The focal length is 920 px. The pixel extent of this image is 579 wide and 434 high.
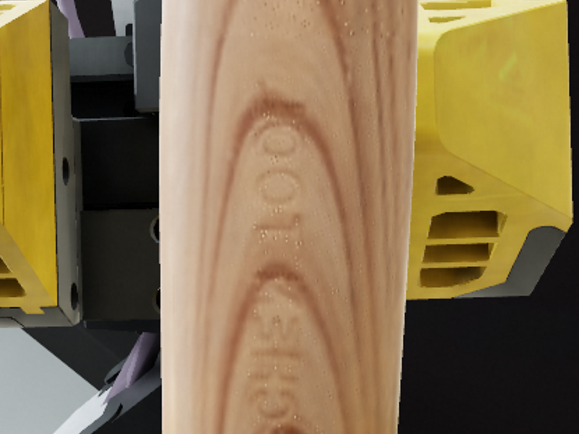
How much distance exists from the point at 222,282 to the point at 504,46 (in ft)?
0.213

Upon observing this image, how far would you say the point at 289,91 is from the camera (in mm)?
77

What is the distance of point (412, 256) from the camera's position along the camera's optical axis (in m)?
0.150

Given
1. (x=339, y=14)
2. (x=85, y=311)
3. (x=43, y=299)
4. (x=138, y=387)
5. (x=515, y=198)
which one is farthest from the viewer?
(x=138, y=387)

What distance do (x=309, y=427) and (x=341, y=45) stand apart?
34 millimetres

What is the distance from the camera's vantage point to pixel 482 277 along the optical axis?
161 millimetres

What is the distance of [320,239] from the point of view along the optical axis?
79mm

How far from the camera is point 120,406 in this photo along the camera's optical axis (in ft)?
0.939

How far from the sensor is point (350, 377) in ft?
0.270

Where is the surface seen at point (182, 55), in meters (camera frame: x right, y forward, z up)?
(-0.009, 0.078, 0.014)

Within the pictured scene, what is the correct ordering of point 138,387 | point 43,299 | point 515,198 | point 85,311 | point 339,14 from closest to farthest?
1. point 339,14
2. point 515,198
3. point 43,299
4. point 85,311
5. point 138,387

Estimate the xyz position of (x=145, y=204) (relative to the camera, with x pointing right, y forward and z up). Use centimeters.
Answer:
(-3.1, 19.7, 0.3)

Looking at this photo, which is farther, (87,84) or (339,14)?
(87,84)

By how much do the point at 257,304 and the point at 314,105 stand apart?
1.8 centimetres

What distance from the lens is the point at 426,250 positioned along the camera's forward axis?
6.04 inches

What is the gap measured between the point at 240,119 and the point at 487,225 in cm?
7.5

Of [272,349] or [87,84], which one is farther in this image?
[87,84]

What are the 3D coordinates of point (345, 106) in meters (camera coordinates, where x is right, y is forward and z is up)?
(0.005, 0.077, 0.009)

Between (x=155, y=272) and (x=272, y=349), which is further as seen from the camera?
(x=155, y=272)

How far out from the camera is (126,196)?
7.74 inches

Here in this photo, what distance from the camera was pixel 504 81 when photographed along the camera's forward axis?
12.7 cm

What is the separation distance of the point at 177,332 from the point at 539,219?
0.073m
